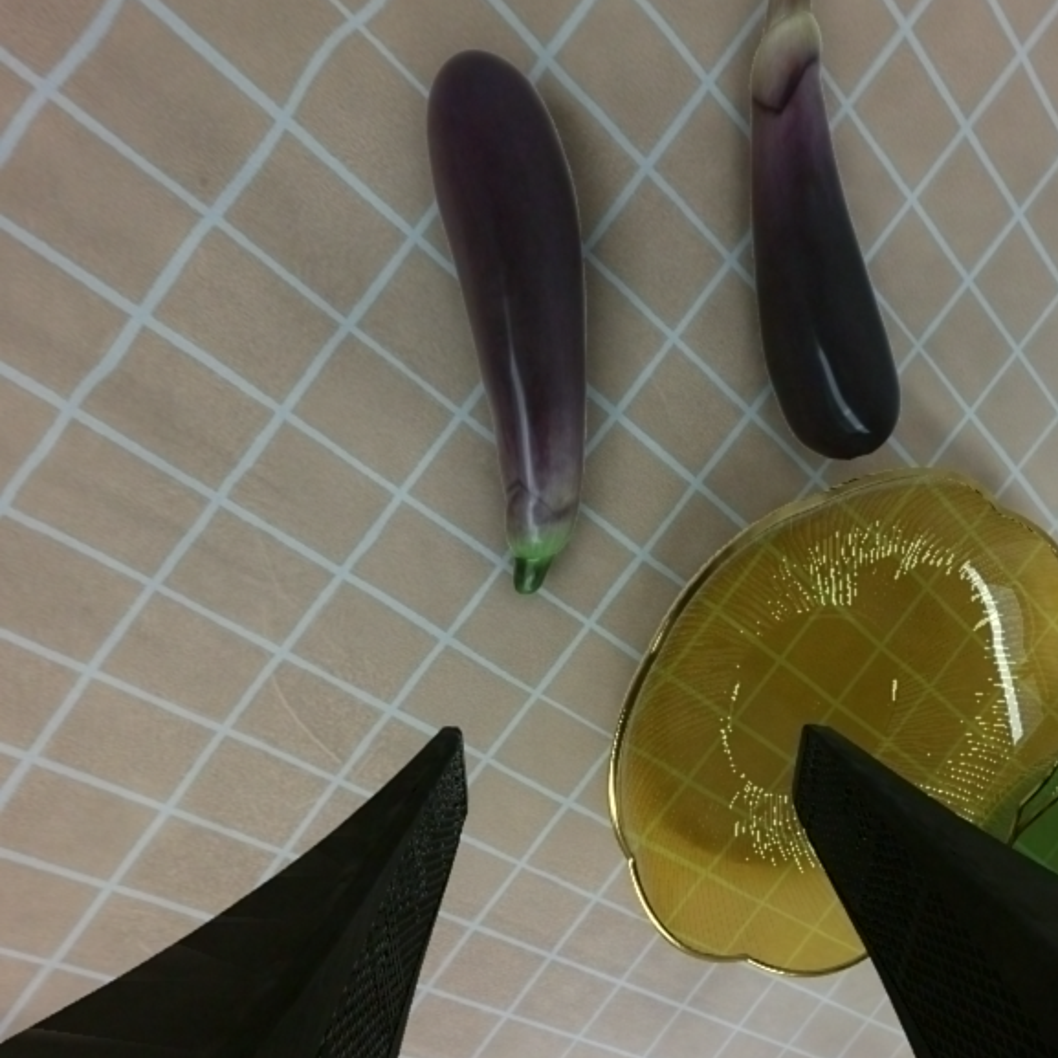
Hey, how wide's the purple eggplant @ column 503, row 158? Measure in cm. About 4 centimeters.
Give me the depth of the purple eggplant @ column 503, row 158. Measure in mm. About 123 millimeters.
